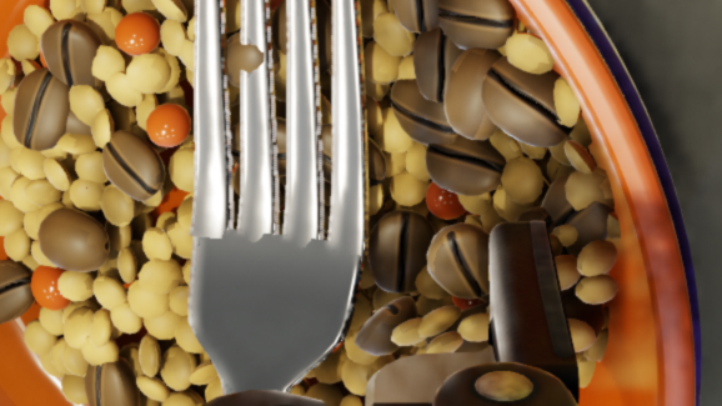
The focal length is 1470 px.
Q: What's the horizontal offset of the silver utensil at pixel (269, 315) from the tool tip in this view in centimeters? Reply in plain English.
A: The TCP must translate sideways to align with the silver utensil at pixel (269, 315), by 5.1 centimetres left.
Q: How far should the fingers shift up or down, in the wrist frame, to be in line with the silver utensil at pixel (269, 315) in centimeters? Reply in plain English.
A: Looking through the wrist camera, the vertical separation between the gripper's forward line and the silver utensil at pixel (269, 315) is 1.1 centimetres down.
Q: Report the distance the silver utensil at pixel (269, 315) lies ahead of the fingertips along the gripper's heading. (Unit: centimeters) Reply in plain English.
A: Projected onto the approach axis, the distance from the fingertips to the silver utensil at pixel (269, 315) comes to 2.2 centimetres.
